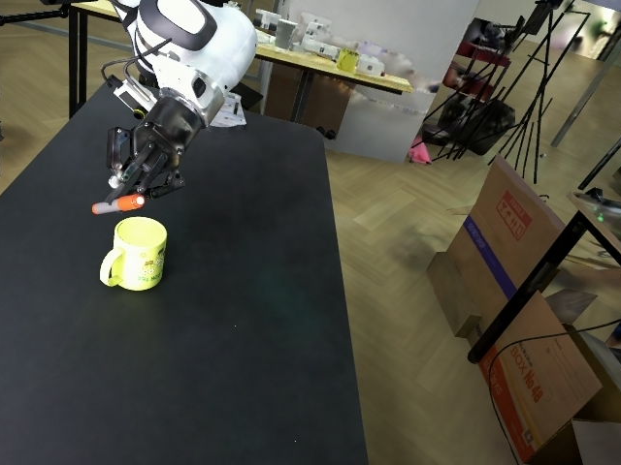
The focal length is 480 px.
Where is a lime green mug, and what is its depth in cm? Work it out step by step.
Pixel: (141, 268)
Endpoints: (128, 288), (141, 217)
Span in pixels = √((141 - 128)² + (288 - 217)²) = 72 px
Real span ≈ 12.3 cm
Depth = focal length · real span / span in pixels = 480 · 12.3 / 72 = 82.0 cm
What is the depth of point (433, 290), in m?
2.236
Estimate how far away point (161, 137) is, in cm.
69.0
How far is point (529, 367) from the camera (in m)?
1.651
